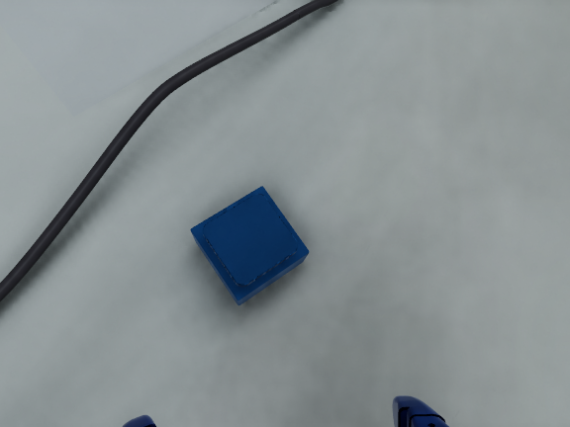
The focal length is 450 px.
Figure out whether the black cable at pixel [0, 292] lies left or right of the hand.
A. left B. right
A
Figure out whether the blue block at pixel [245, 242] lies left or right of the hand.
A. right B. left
B
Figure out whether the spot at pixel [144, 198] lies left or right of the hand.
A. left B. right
A
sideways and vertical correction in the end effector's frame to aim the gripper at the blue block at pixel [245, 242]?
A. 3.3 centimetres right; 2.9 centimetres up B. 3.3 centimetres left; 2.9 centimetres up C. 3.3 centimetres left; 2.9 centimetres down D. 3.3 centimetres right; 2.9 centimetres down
B
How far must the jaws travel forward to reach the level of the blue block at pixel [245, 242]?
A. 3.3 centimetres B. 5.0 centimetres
B
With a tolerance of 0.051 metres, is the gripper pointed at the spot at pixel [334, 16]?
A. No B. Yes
A
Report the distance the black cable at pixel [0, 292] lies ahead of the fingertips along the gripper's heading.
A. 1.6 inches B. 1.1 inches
A
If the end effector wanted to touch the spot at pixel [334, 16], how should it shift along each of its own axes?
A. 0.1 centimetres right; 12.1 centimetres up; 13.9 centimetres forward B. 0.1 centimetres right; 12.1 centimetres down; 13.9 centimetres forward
A
